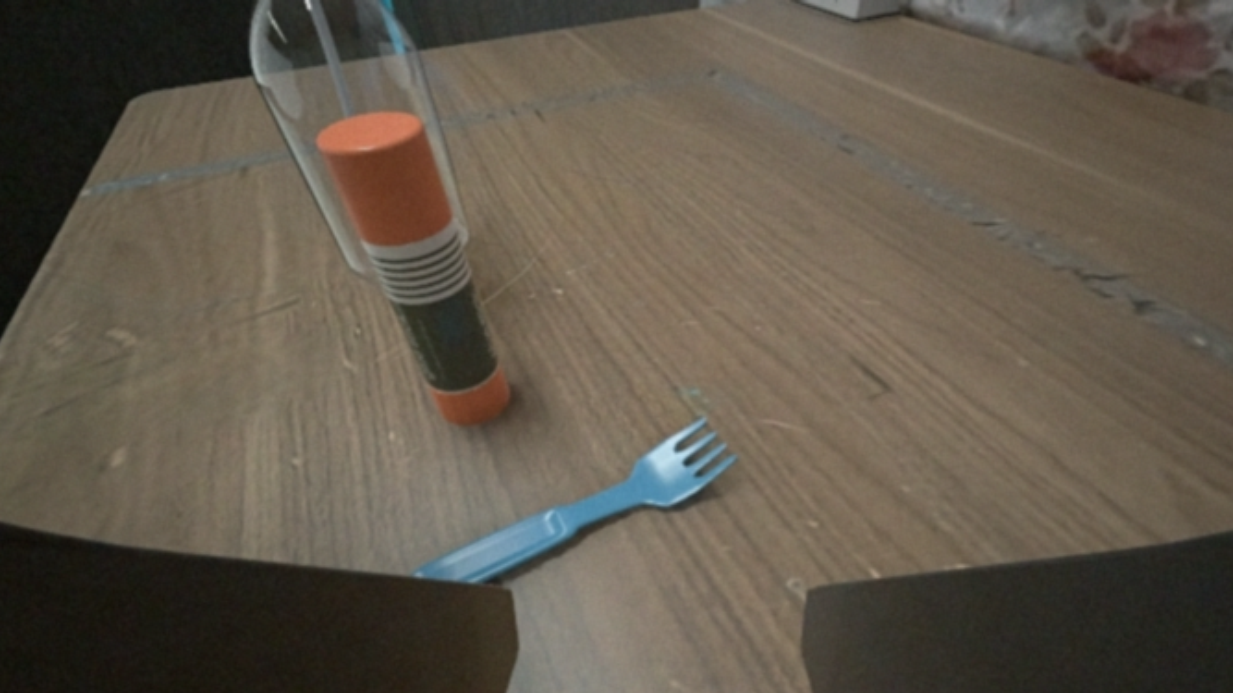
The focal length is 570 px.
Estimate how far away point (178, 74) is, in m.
1.321
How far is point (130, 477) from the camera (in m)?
0.201
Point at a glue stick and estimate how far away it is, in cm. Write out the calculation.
Location: (439, 340)
Edges: (405, 336), (484, 310)
Span in pixels = sqrt((484 - 405)^2 + (336 - 310)^2) = 83 px
Actual span ≈ 2.6 cm
Depth = focal length * actual span / span in pixels = 570 * 2.6 / 83 = 17.9 cm
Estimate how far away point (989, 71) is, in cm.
47.7
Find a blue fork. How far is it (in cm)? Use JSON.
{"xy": [512, 544], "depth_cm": 17.3}
